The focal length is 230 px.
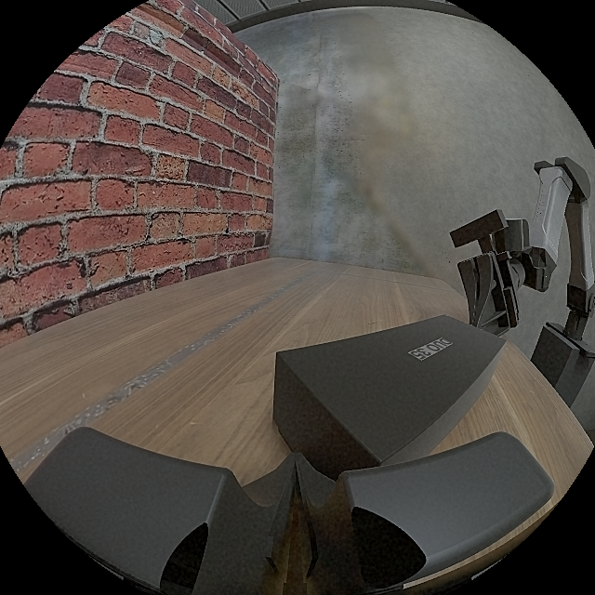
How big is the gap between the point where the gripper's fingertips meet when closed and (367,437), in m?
0.057

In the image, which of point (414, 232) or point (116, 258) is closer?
point (116, 258)

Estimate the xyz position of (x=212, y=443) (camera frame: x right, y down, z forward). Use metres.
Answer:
(-0.058, 0.099, 0.126)

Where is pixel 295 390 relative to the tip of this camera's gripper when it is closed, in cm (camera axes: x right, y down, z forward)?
(0.0, -4.1, 0.4)

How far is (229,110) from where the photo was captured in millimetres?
530

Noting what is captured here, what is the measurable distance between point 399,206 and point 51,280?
105.4cm

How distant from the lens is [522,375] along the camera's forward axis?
0.185 metres

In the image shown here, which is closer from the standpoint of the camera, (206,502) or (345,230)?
(206,502)

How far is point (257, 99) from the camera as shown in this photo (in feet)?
2.106

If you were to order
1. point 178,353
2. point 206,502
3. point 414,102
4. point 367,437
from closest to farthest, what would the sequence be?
point 206,502
point 367,437
point 178,353
point 414,102

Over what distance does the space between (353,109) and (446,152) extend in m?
0.435

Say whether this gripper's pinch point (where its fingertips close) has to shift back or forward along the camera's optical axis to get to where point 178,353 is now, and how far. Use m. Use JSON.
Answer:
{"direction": "forward", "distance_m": 0.125}

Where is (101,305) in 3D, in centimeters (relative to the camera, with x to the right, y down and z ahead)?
(-38.0, 1.5, 33.0)

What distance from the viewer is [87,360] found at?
17.8 centimetres

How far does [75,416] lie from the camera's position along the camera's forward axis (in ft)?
0.346

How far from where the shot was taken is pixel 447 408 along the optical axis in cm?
8.1

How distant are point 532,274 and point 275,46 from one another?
1.526 meters

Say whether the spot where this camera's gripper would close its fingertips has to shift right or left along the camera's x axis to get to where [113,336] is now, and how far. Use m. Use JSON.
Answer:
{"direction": "left", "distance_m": 0.249}

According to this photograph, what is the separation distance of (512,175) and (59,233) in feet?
4.642

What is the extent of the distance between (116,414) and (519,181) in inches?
51.75

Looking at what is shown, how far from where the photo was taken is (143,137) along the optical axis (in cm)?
32.1

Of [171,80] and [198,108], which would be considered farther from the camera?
[198,108]

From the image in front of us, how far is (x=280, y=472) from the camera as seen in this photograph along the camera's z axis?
64mm

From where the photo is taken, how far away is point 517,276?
22.2 cm

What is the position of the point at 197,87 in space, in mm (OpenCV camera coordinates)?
(-268, -561, 387)

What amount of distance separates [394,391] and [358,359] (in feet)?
0.107

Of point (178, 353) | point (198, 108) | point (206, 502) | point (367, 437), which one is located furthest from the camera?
point (198, 108)
